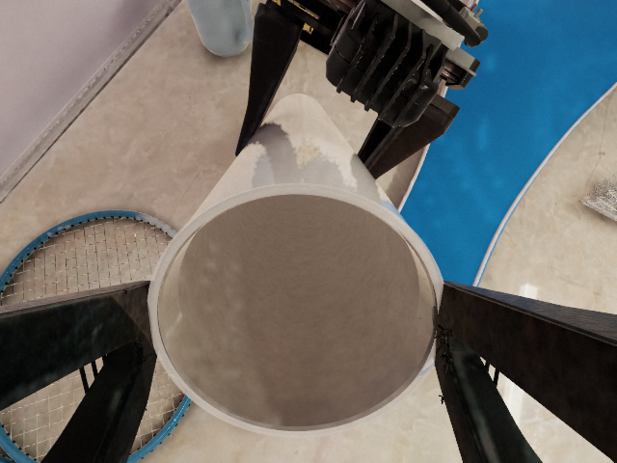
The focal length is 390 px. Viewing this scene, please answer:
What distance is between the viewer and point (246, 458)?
0.324m

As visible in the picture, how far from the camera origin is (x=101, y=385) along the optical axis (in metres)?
0.075

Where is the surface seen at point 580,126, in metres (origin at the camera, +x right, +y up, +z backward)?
(0.345, 0.132, -0.493)

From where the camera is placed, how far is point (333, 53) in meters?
0.121

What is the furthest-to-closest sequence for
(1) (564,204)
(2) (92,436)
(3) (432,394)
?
(1) (564,204) > (3) (432,394) > (2) (92,436)

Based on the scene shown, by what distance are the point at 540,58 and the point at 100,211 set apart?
22.51 inches

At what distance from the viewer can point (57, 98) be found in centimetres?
50.0

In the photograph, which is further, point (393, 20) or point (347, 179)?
point (393, 20)

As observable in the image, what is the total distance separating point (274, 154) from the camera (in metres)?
0.106

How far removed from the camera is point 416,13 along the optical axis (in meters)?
0.123

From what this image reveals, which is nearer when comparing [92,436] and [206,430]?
[92,436]

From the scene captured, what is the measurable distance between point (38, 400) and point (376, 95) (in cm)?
38.6

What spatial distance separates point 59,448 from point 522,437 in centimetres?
8.0

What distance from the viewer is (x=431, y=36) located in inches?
4.98

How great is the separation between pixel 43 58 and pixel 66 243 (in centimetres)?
23.4

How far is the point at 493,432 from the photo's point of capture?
0.069m

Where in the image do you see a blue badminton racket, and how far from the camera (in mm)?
[26,254], 389 mm

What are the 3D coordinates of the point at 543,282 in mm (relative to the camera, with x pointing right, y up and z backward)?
(241, -52, -400)
